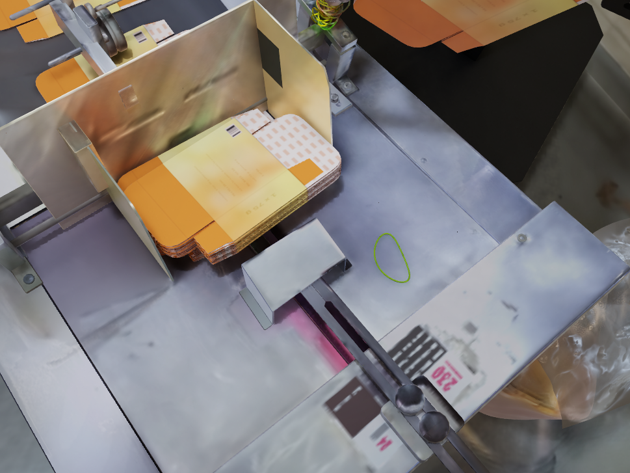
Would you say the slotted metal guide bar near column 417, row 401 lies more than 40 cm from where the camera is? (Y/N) Y
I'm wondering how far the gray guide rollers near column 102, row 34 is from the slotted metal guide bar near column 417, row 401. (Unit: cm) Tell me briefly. Just about 46.5 cm.
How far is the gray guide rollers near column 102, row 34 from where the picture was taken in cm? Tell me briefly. 63.4 cm or so.
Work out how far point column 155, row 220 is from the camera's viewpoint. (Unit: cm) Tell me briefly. Depth: 62.1 cm.
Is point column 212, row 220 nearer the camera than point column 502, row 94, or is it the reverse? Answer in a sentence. Point column 212, row 220 is closer to the camera.
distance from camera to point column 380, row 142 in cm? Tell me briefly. Looks like 74.1 cm.
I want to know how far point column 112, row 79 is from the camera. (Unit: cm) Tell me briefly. Maybe 57.9 cm.
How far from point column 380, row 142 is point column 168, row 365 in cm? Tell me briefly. Best guess: 34.4 cm.
